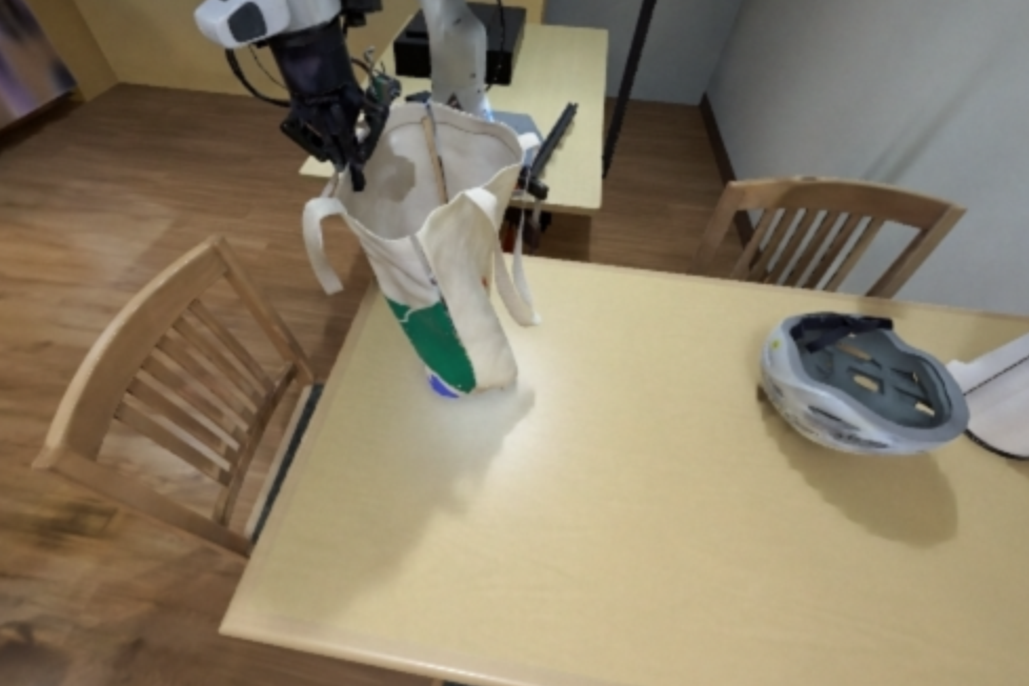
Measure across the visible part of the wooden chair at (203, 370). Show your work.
True size ~ 46.3 cm
Edge pixels: (139, 515), (248, 272)
Apparent size = sqrt((248 - 139)**2 + (515 - 272)**2) = 266 px
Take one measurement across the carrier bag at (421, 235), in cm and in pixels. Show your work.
True size ~ 37.4 cm
Edge pixels: (421, 103), (421, 361)
Apparent size = 361 - 103 = 258 px
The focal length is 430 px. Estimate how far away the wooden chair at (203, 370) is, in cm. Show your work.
Distance from the camera = focal length * true size / apparent size = 430 * 46.3 / 266 = 74.8 cm
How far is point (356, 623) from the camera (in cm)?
52.1
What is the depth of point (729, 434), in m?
0.684
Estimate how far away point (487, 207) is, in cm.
47.8
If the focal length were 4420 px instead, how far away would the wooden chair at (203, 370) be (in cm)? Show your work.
Distance from the camera = focal length * true size / apparent size = 4420 * 46.3 / 266 = 769.3 cm
